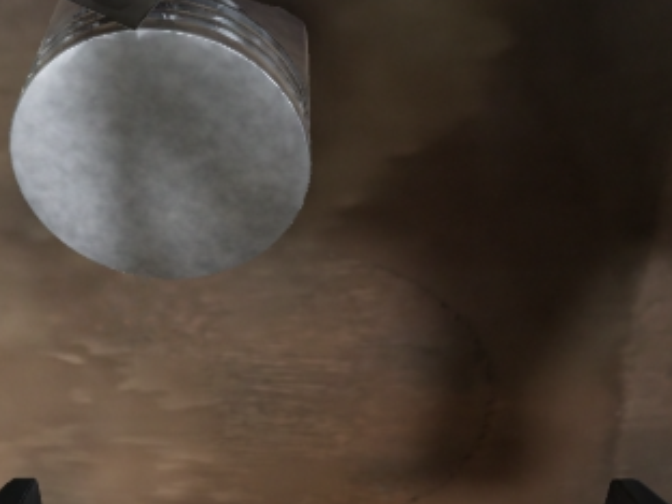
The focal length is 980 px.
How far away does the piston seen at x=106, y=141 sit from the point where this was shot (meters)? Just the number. 0.162
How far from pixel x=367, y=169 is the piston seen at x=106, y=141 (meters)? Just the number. 0.070
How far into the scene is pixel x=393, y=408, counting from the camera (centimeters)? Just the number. 26.6
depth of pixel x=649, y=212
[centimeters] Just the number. 22.6
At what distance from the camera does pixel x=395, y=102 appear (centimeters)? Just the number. 20.5
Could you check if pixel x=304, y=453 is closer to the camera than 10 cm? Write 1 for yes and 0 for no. 0
